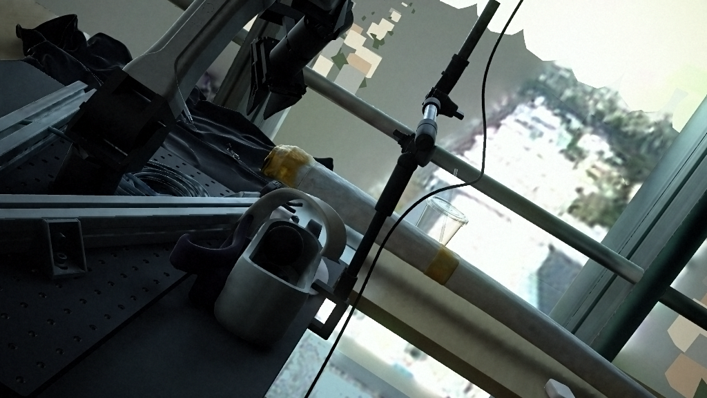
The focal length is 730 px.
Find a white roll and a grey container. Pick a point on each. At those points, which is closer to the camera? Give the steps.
White roll: at (447, 263), depth ~ 130.2 cm
Grey container: at (268, 275), depth ~ 72.3 cm
Compare the depths: 72.3 < 130.2
Closer to the camera: grey container
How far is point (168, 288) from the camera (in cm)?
74.0
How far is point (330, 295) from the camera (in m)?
0.949
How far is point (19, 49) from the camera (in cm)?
133.2
